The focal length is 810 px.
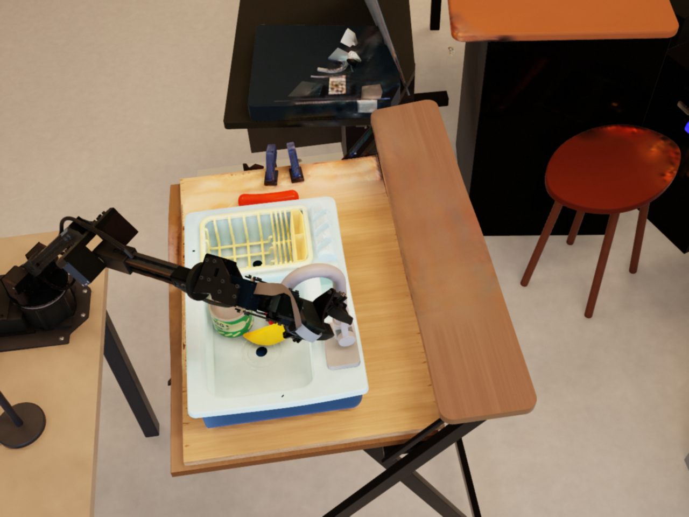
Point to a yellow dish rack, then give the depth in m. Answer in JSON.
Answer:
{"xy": [295, 239], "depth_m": 1.343}

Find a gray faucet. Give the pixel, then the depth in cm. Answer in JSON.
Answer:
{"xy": [309, 270], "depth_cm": 106.3}

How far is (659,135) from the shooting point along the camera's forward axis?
200.7 centimetres

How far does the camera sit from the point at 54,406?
127.0 cm

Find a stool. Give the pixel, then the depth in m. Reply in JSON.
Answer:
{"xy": [637, 170], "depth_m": 1.936}

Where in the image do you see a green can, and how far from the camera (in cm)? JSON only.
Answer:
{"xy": [241, 327], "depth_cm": 127.0}

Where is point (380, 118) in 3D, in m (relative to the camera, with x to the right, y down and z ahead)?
(0.067, -0.260, 1.498)

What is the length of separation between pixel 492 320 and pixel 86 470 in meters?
0.645

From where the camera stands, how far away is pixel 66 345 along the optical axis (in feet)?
4.403

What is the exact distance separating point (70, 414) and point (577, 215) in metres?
1.517

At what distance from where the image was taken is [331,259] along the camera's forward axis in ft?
4.273

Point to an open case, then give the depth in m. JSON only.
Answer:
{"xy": [350, 54], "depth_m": 1.809}

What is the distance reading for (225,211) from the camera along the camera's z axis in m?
1.382

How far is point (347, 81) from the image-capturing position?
5.879ft

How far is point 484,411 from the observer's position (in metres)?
1.114

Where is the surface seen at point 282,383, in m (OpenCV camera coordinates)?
(-0.094, 0.191, 1.234)

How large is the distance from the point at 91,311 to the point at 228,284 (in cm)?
49.8

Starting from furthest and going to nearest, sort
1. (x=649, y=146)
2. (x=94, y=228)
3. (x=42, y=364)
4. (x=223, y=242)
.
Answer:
(x=649, y=146)
(x=223, y=242)
(x=42, y=364)
(x=94, y=228)

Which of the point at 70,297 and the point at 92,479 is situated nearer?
the point at 92,479

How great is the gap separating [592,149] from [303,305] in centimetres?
119.9

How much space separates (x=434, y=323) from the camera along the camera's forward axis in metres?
1.208
